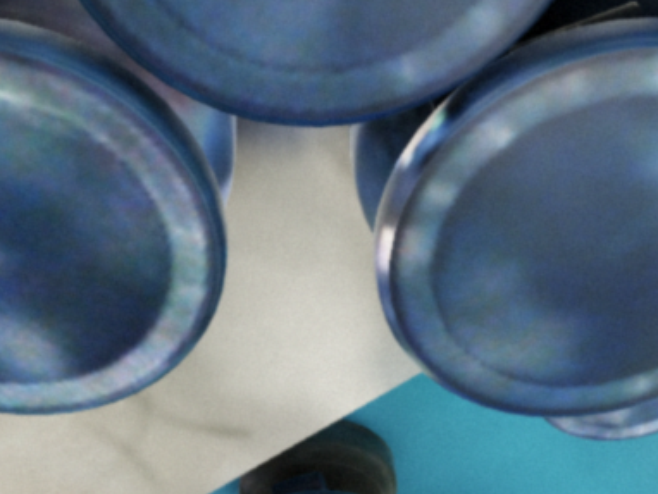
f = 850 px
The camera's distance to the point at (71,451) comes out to 194mm.
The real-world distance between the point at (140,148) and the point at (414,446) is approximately 252mm.
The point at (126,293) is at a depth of 117mm.
